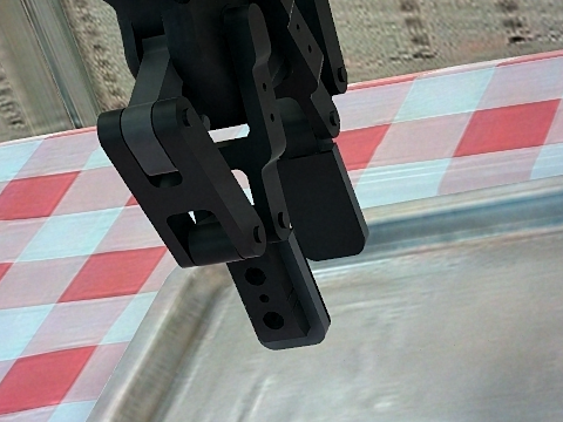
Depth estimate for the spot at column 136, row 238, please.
923 mm.
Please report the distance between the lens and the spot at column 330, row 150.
662 mm.
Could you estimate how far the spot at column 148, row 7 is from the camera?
580 mm.
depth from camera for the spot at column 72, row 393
815 mm.
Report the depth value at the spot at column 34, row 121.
1319 mm.
